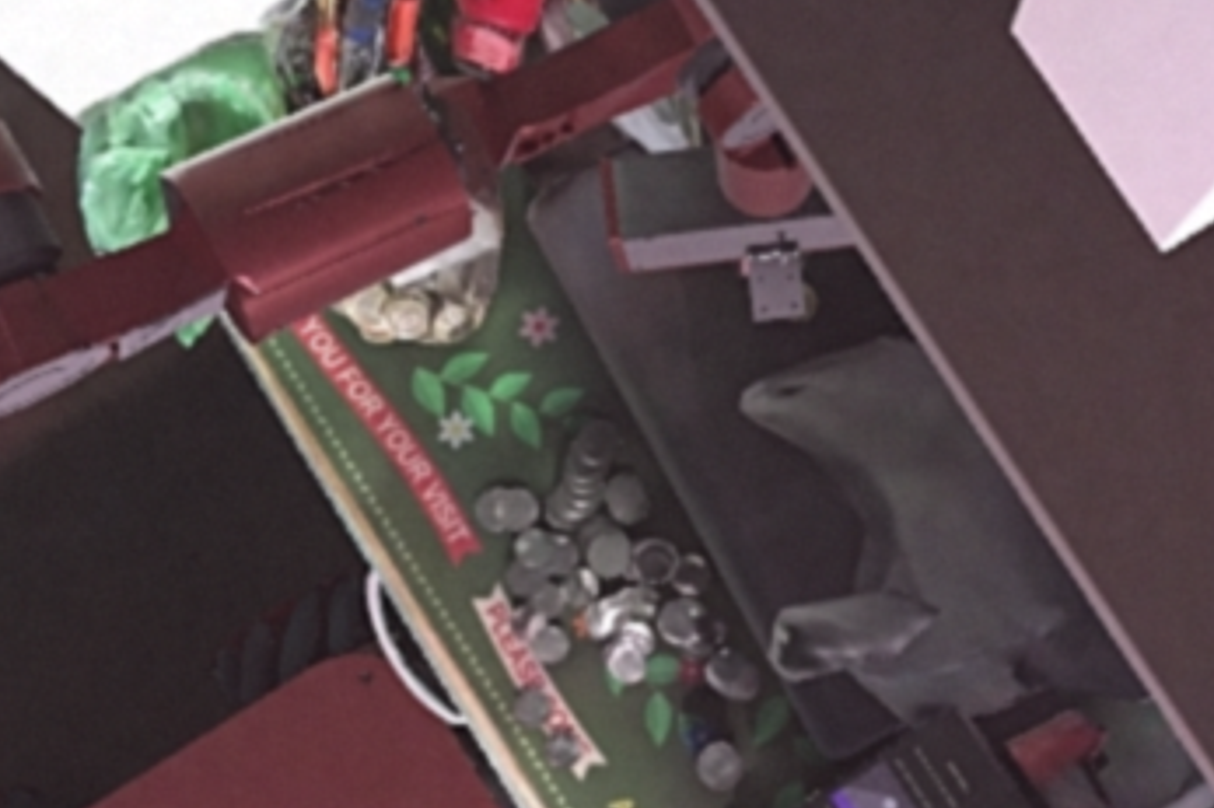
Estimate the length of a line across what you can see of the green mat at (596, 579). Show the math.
Physical span: about 15.9 cm
Edges: (461, 668), (691, 518)
Span in pixels = sqrt((691 - 461)^2 + (668 - 518)^2) = 275 px
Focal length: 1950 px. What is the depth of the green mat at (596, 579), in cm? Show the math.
Depth = focal length * physical span / span in pixels = 1950 * 15.9 / 275 = 112.7 cm
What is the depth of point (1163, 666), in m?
0.535
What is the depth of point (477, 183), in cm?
78.4
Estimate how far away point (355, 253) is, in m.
0.729
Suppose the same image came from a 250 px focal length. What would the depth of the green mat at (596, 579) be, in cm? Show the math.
Depth = focal length * physical span / span in pixels = 250 * 15.9 / 275 = 14.5 cm
